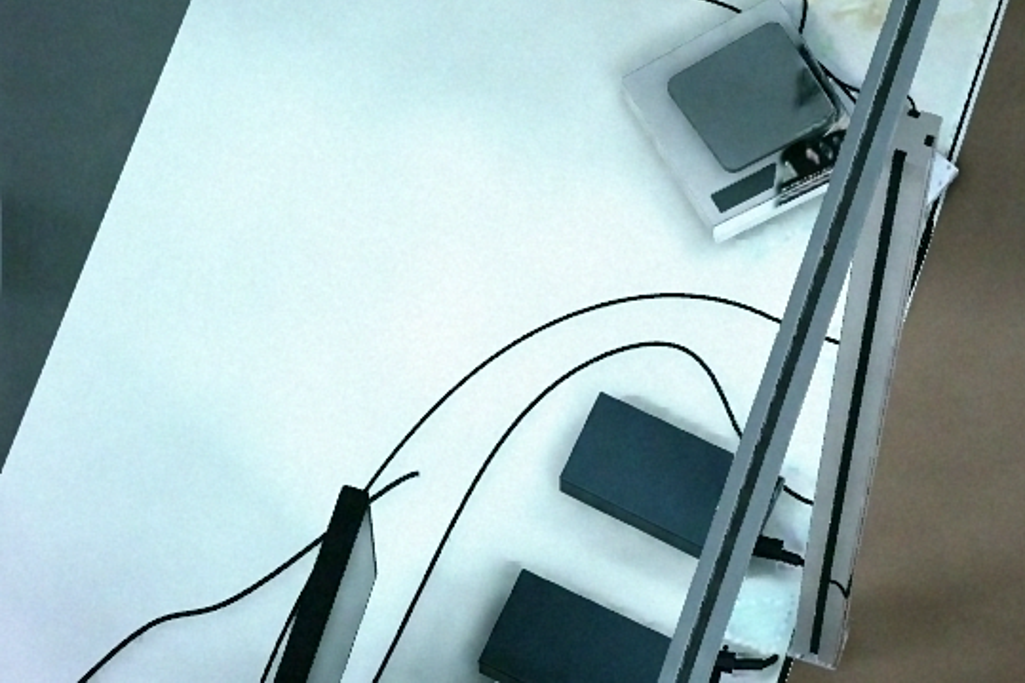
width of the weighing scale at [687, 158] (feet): 0.6
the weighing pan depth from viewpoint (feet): 15.2
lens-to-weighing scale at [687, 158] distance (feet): 15.1
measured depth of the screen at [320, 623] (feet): 13.6
